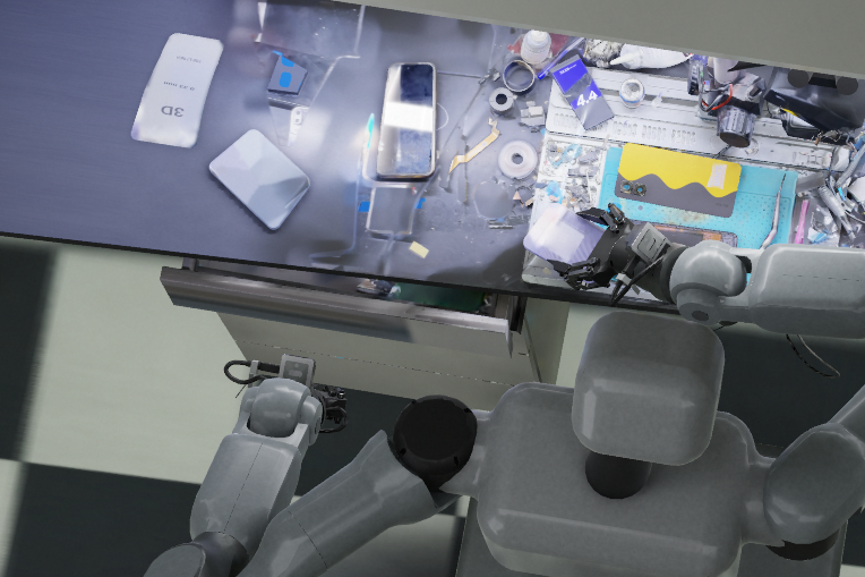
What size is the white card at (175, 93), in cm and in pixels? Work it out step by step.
True size: about 15.9 cm
Endpoints: (162, 143), (192, 35)
Size in pixels = sqrt((192 - 162)^2 + (143 - 35)^2) = 112 px
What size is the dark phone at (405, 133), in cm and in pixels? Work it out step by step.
True size: about 16.3 cm
Endpoints: (405, 177), (407, 62)
Size in pixels = sqrt((407 - 405)^2 + (177 - 62)^2) = 115 px
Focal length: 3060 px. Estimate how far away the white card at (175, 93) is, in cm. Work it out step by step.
Depth = focal length * true size / size in pixels = 3060 * 15.9 / 112 = 434.4 cm
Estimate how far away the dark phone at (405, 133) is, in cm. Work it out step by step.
Depth = focal length * true size / size in pixels = 3060 * 16.3 / 115 = 433.7 cm
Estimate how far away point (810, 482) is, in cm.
348.1
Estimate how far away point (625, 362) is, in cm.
317.7
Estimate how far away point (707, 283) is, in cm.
374.1
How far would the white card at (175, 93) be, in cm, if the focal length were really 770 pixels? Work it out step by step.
Depth = focal length * true size / size in pixels = 770 * 15.9 / 112 = 109.3 cm
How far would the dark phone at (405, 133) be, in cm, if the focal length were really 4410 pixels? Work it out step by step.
Depth = focal length * true size / size in pixels = 4410 * 16.3 / 115 = 625.1 cm
